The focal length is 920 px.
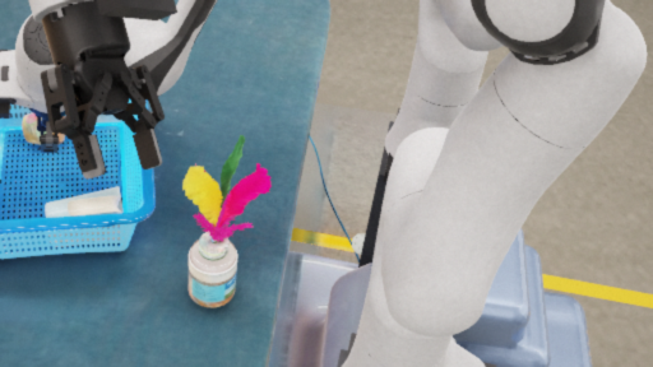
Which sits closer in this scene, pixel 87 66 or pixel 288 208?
pixel 87 66

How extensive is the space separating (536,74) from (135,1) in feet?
1.193

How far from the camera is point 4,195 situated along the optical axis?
1400 mm

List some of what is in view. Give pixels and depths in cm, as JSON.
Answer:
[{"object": "clear jar", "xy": [207, 293], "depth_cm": 126.9}, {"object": "colorful feather toy", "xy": [218, 244], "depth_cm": 124.3}]

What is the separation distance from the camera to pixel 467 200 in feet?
2.837

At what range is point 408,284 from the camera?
87.7 cm

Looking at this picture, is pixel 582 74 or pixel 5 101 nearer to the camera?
pixel 582 74

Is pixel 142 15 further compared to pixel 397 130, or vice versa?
pixel 397 130

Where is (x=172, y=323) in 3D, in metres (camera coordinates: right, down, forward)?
(-0.212, 0.193, 1.271)

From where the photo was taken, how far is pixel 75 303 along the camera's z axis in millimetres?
1275

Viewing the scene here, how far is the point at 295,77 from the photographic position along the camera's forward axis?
1684mm

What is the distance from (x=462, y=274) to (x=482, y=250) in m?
0.031

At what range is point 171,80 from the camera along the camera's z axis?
1193mm

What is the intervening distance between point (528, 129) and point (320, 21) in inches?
41.84

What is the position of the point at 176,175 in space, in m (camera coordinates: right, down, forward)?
(-0.239, -0.013, 1.473)

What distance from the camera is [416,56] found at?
1416 millimetres

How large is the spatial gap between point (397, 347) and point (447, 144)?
27.6cm

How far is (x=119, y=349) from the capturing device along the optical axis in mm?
1231
